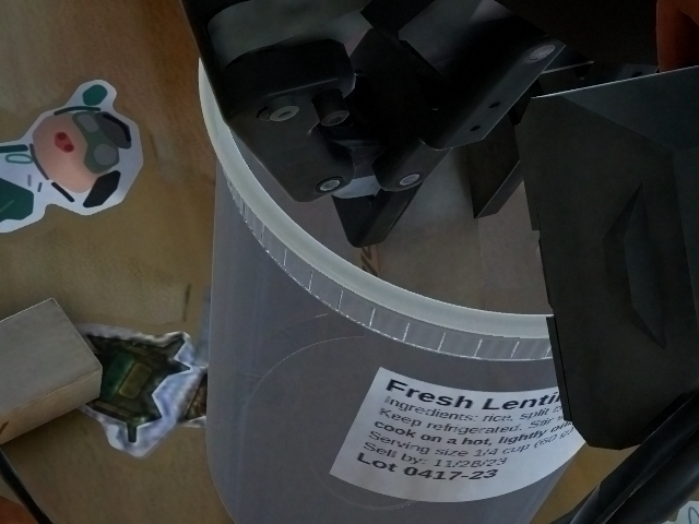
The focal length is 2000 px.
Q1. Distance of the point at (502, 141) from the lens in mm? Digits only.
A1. 421

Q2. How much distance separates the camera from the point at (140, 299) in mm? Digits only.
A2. 522

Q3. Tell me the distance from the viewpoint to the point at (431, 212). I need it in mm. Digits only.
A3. 440

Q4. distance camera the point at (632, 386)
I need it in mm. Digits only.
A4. 244

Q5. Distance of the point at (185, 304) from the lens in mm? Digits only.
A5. 524

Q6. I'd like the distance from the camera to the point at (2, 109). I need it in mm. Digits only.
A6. 552

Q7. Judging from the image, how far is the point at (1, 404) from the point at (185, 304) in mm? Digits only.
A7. 64

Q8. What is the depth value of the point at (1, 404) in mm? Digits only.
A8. 480

